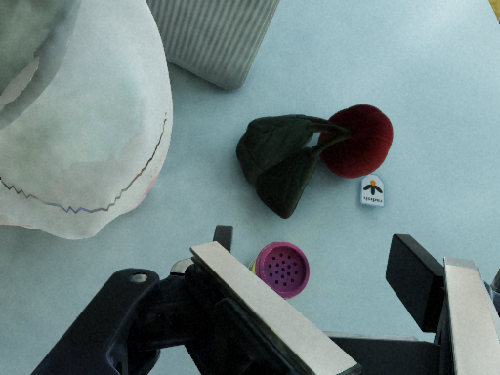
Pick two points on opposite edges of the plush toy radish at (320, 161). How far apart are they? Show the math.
Physical size ≈ 15.9 cm
Opposite edges: (242, 170), (387, 154)
Apparent size = √((387 - 242)² + (170 - 154)²) = 146 px
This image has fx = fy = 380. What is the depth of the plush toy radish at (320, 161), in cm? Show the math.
Depth = focal length × physical size / apparent size = 380 × 15.9 / 146 = 41.4 cm
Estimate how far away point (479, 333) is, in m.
0.080
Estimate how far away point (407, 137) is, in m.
0.528
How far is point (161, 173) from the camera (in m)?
0.391
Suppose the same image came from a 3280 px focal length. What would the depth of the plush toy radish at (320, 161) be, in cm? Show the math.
Depth = focal length × physical size / apparent size = 3280 × 15.9 / 146 = 357.2 cm
